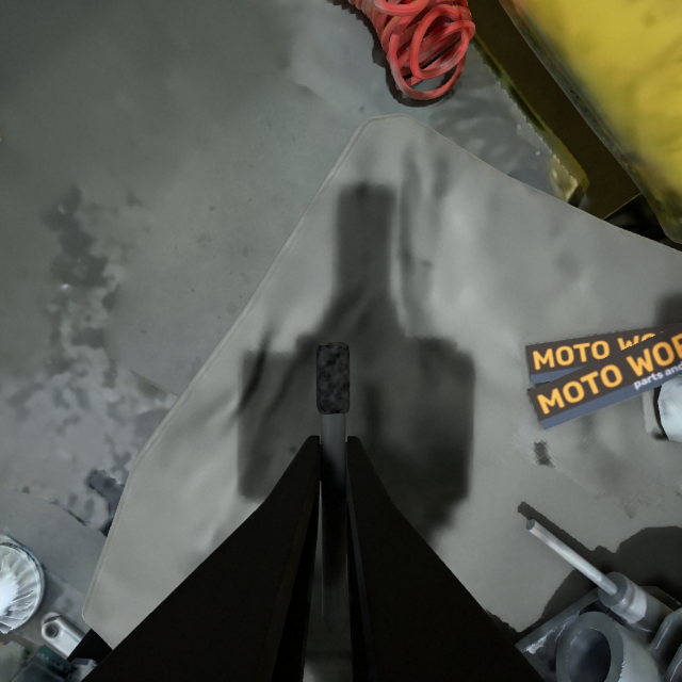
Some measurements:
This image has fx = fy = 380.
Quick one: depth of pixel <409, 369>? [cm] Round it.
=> 18 cm.
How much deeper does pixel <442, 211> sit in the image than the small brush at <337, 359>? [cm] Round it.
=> 8 cm.
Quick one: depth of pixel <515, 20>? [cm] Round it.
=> 40 cm.
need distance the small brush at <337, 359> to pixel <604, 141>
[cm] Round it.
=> 46 cm.
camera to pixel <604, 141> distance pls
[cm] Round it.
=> 40 cm.
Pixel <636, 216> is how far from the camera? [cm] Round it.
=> 43 cm.
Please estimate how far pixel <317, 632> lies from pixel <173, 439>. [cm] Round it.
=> 11 cm.
